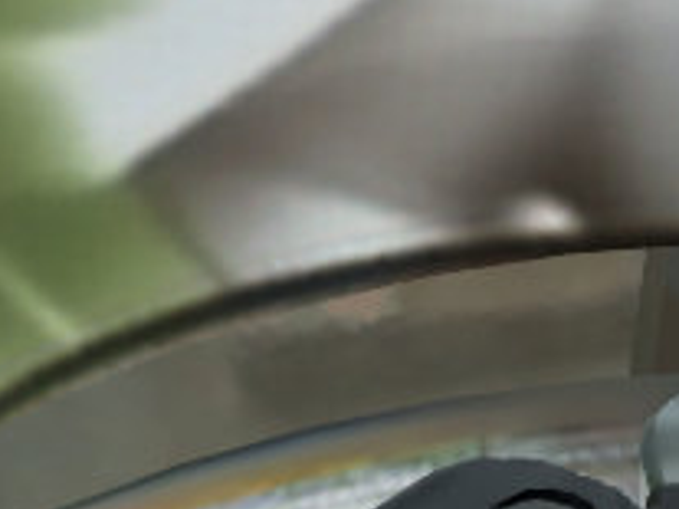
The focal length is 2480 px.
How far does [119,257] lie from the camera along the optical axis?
19.4cm

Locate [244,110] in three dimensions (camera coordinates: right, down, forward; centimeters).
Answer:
(-0.7, -1.1, 18.9)

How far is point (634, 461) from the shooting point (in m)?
0.174

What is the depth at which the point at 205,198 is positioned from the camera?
0.629 feet

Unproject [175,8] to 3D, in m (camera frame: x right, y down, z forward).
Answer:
(-0.012, -0.018, 0.185)

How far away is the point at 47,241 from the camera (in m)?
0.193

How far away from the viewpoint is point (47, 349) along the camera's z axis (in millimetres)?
197

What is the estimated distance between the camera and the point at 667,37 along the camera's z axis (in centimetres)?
18.5

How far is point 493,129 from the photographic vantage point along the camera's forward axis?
0.619 feet

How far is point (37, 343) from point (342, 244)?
0.084ft

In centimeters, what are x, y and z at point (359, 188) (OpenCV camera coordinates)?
(0.2, -0.5, 19.1)

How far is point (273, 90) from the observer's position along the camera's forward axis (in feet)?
0.616

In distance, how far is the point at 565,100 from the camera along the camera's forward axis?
188 mm
